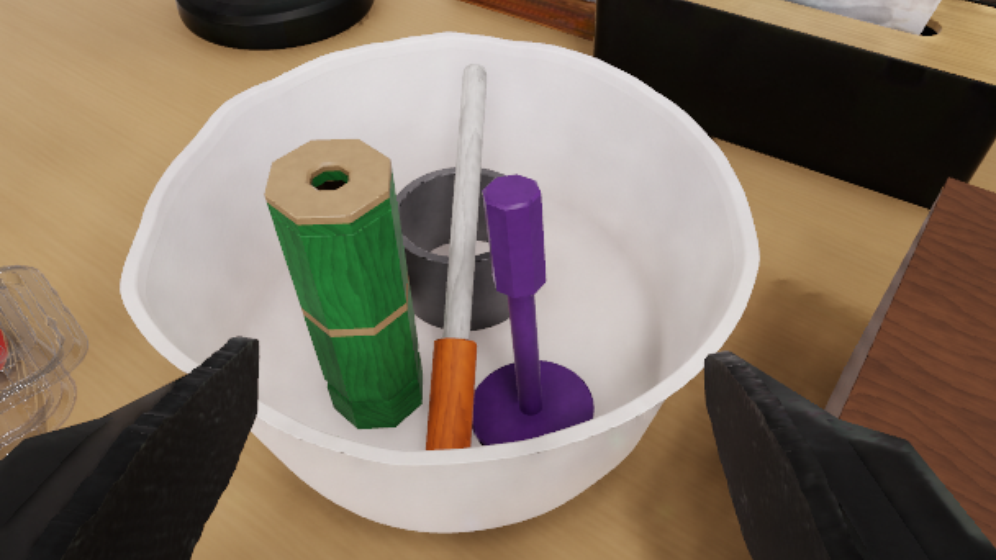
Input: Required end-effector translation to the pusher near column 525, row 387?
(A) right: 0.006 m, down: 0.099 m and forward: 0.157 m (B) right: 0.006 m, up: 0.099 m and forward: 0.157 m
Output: (A)
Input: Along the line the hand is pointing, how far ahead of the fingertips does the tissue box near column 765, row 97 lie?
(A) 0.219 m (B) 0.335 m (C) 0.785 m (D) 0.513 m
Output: (B)
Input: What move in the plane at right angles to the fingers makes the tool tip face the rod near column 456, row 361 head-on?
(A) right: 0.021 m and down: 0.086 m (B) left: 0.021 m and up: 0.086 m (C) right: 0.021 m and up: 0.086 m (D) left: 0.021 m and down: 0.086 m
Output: (D)
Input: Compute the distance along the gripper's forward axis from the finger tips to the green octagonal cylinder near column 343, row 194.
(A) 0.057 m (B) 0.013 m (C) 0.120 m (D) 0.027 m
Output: (C)
